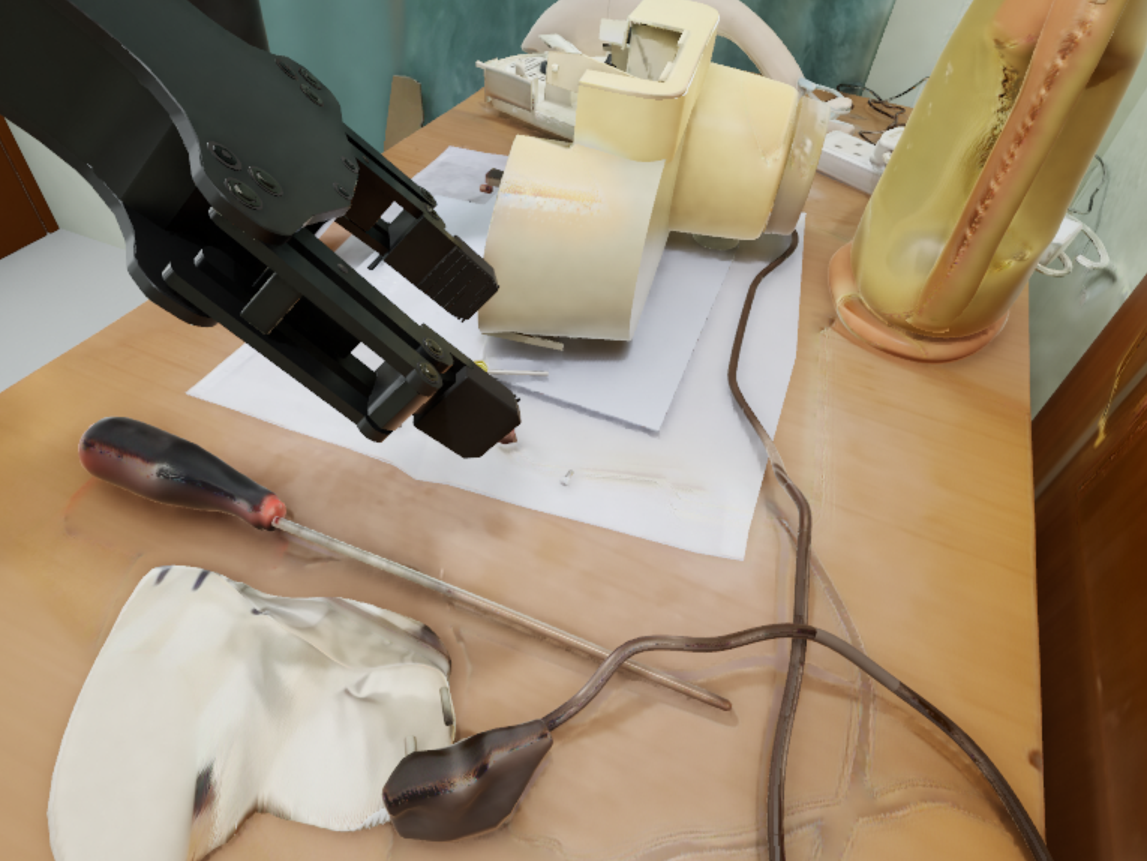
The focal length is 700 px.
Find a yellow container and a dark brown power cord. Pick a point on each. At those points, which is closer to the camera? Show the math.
Yellow container: at (1018, 102), depth ~ 38.5 cm
Dark brown power cord: at (440, 807), depth ~ 25.2 cm
Comparison: 25.2 < 38.5
Closer to the camera: dark brown power cord
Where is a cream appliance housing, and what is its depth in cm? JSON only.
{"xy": [648, 128], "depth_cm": 37.8}
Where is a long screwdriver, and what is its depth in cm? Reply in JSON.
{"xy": [146, 455], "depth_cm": 35.3}
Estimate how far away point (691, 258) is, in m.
0.57
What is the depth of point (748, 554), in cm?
37.6
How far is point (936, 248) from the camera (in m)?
0.46
